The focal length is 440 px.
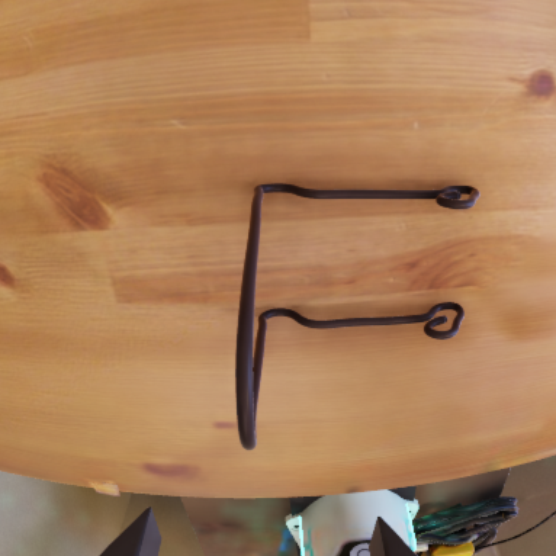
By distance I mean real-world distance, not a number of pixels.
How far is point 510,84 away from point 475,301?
131 millimetres

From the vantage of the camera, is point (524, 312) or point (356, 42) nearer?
point (356, 42)

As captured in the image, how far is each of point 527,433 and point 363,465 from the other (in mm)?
140

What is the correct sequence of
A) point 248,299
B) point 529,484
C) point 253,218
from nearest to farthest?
point 248,299 → point 253,218 → point 529,484

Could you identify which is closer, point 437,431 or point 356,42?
point 356,42

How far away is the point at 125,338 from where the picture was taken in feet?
0.863

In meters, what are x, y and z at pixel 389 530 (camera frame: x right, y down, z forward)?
(0.025, 0.060, 0.088)

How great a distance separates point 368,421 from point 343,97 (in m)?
0.212

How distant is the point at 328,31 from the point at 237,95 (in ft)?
0.186

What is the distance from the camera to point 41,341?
10.47 inches

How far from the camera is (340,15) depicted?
18.7 centimetres

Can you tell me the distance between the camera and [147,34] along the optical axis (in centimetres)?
19.0

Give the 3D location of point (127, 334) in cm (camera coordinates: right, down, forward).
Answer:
(-9.4, 3.7, 26.2)

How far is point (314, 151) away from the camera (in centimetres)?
21.6

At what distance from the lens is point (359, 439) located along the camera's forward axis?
29.8 cm

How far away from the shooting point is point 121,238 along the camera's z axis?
236 mm

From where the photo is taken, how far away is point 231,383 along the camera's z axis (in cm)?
27.6
